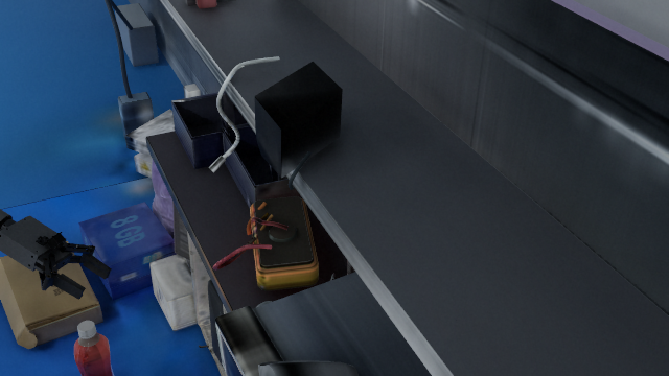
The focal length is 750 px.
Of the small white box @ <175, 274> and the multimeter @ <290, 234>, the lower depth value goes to the multimeter.
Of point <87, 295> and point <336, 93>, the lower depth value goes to point <336, 93>.
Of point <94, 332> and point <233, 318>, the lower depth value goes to point <233, 318>.
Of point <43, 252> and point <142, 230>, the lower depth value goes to point <43, 252>.
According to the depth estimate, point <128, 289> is 1.7m from the camera.
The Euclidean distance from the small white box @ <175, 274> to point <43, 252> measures 0.3m.
